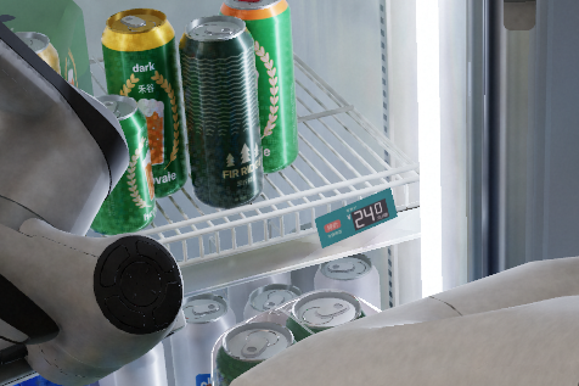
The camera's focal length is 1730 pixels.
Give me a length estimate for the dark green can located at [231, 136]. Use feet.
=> 0.6 feet.
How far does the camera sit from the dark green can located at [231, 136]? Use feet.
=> 5.0 feet.
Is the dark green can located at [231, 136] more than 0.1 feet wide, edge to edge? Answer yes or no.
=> Yes.
